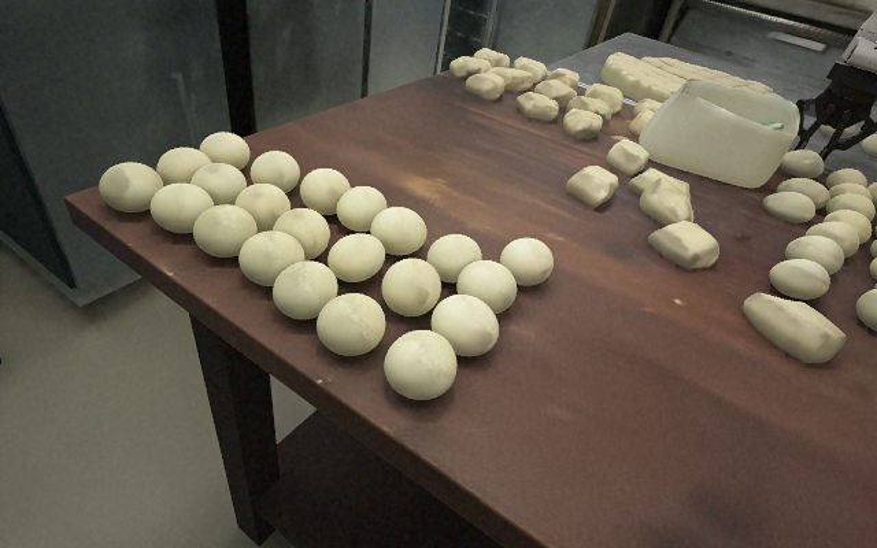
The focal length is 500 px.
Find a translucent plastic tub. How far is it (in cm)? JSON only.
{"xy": [732, 139], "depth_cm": 77.8}
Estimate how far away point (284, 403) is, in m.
1.341
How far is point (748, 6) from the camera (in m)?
2.241
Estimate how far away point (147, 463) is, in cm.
116.5
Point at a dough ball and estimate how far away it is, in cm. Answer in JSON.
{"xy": [365, 322], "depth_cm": 41.0}
